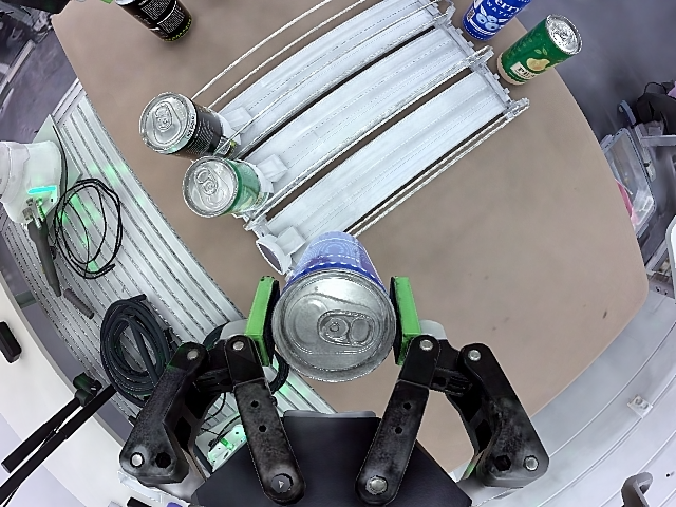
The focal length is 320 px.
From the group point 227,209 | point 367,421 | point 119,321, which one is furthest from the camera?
point 119,321

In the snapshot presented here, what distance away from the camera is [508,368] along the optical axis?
16.99 inches

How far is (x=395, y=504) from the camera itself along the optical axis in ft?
0.223

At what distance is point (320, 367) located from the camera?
13.3 cm

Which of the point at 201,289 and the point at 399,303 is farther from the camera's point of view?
the point at 201,289

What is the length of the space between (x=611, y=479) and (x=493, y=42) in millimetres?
1566

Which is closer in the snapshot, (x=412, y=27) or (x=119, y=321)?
(x=412, y=27)

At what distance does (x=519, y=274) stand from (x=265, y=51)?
0.464 meters

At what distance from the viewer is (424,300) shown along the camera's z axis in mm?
410

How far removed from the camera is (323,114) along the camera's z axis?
1.178 ft

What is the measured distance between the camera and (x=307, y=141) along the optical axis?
36.5 centimetres

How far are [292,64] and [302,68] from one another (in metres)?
0.015

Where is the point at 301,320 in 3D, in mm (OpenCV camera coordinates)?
(-15, 28, 129)

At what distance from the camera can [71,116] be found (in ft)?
1.603

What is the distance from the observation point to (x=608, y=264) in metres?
0.402

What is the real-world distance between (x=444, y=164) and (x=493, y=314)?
0.732ft

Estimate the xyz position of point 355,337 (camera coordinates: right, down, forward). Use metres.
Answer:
(0.007, 0.035, 0.130)
